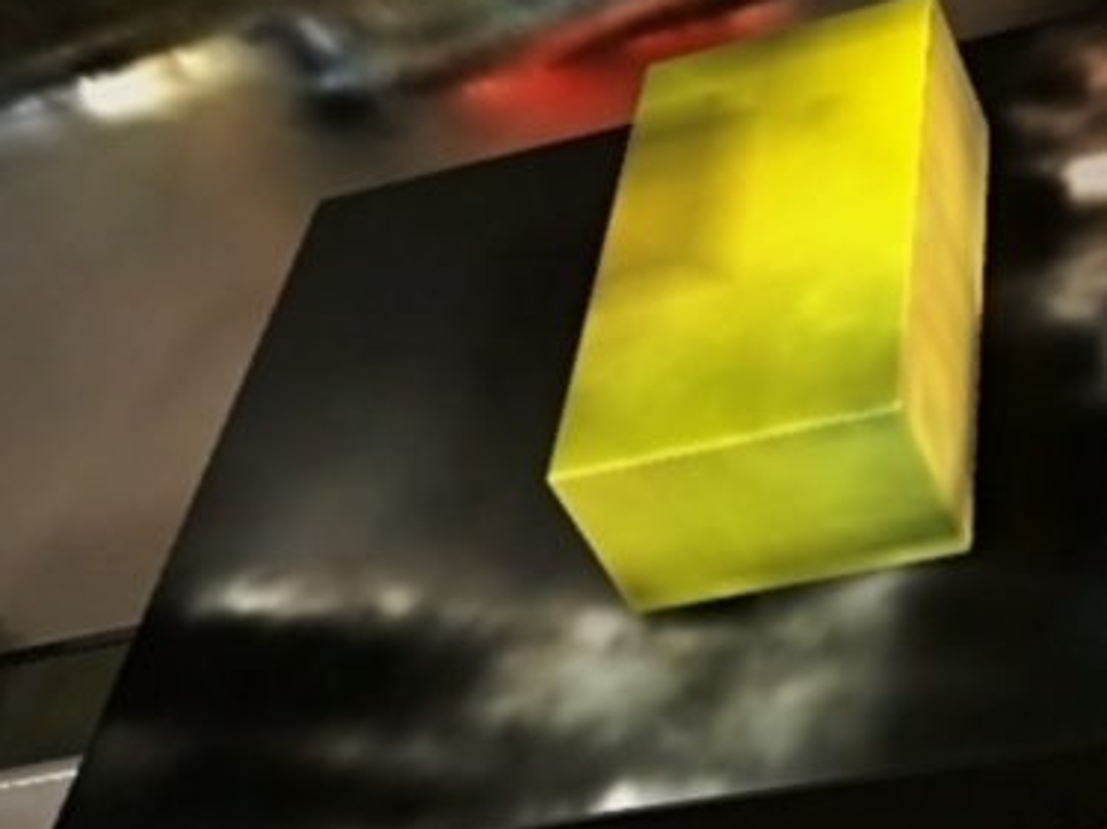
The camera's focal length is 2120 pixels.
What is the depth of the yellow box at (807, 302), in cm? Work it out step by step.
Physical size: about 10.4 cm
Opposite edges: (592, 293), (979, 310)
Apparent size = sqrt((979 - 592)^2 + (310 - 293)^2) = 387 px
Distance = focal length * physical size / apparent size = 2120 * 10.4 / 387 = 57.0 cm
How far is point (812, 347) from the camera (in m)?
0.516
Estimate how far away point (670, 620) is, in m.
0.545
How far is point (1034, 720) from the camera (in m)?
0.480
